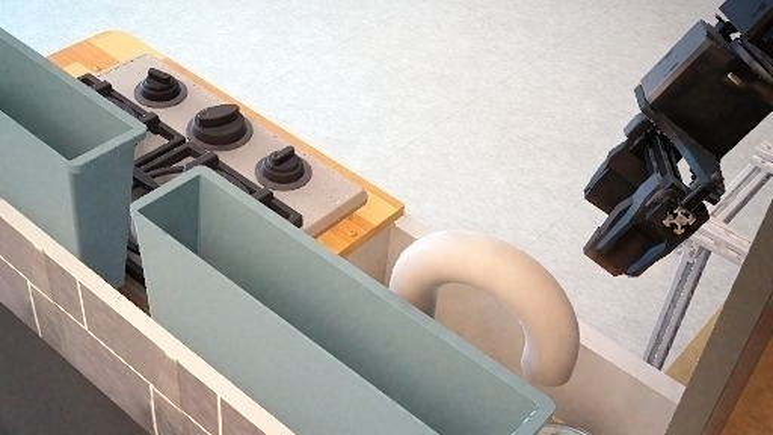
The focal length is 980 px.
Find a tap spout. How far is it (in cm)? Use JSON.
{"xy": [489, 260], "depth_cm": 46.5}
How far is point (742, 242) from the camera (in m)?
0.83
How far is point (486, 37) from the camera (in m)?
2.05
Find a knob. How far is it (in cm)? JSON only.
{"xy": [218, 124], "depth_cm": 84.4}
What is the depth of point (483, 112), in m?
1.84
